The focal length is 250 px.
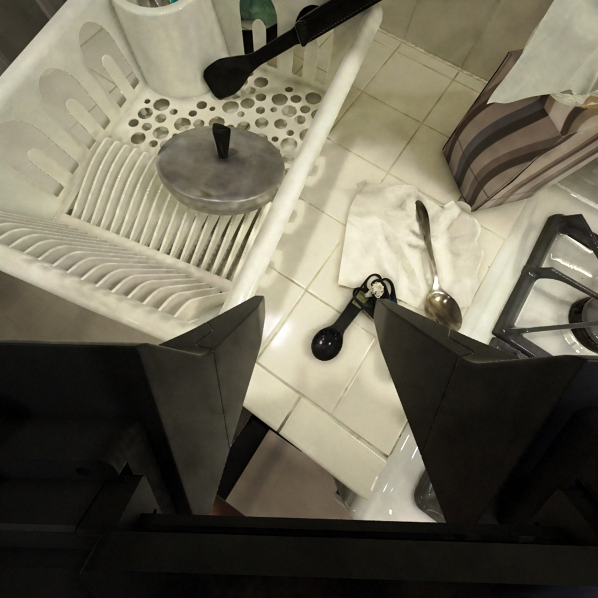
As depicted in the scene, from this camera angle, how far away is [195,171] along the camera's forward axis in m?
0.292

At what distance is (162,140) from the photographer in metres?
0.369

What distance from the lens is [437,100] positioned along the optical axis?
1.356ft

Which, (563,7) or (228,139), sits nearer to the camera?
(563,7)

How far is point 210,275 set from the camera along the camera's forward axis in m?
0.322

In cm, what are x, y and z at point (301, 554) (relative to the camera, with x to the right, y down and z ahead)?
(0.0, 2.6, 2.6)

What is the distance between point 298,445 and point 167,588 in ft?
0.984

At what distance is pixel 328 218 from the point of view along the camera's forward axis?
1.184 ft

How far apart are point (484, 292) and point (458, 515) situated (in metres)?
0.364

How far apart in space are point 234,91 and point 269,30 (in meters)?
0.094

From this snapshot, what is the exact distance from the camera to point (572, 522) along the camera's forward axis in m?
0.037

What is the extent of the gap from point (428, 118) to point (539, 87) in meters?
0.199

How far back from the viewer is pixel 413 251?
0.343 m

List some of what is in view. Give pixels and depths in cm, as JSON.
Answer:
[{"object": "silver pot lid", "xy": [204, 159], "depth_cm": 30.3}, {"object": "grate", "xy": [541, 249], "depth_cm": 36.2}, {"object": "white dish rack", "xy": [141, 301], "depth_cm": 23.9}, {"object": "measuring spoons", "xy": [326, 346], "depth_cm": 31.8}, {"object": "white cloth", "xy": [374, 237], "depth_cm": 34.6}, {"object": "metal spoon", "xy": [440, 299], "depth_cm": 33.2}]

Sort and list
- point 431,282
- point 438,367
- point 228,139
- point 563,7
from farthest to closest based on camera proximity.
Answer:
point 431,282
point 228,139
point 563,7
point 438,367

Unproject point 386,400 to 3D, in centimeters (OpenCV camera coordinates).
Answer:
(10.6, 12.3, 30.7)

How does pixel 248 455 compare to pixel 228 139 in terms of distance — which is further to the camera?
pixel 248 455

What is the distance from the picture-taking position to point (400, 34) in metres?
0.436
